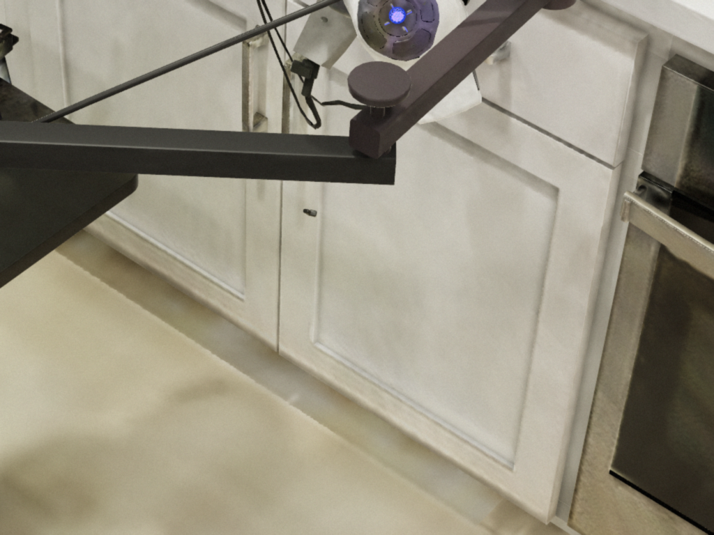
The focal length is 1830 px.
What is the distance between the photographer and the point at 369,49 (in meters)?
1.536

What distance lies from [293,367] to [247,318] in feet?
0.564

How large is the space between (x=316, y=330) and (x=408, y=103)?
4.518ft

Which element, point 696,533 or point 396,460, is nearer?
point 696,533

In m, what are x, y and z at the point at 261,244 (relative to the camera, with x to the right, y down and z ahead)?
(-0.122, -0.030, 2.352)

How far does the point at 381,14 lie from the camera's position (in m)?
1.521

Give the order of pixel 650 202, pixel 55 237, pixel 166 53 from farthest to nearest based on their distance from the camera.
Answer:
pixel 166 53, pixel 650 202, pixel 55 237

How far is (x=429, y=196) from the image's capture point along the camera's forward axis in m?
2.098

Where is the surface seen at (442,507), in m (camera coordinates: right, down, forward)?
(0.114, 0.320, 2.438)

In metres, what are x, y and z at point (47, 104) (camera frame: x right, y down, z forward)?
(-0.425, -0.223, 2.509)

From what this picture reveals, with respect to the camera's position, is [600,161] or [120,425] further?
[120,425]

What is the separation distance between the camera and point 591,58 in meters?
1.811

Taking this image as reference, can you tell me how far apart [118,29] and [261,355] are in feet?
1.806

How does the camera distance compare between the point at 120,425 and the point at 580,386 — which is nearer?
the point at 580,386

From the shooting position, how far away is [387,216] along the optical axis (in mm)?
2168

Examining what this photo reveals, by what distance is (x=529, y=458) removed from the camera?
87.55 inches

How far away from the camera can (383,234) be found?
219.0 cm

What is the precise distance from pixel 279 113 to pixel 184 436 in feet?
1.793

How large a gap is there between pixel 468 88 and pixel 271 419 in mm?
974

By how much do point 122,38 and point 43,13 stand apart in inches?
5.48

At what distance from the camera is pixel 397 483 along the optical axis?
246.5 centimetres

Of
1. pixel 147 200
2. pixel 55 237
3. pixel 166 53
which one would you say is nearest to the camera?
pixel 55 237

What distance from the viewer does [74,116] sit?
2496 millimetres
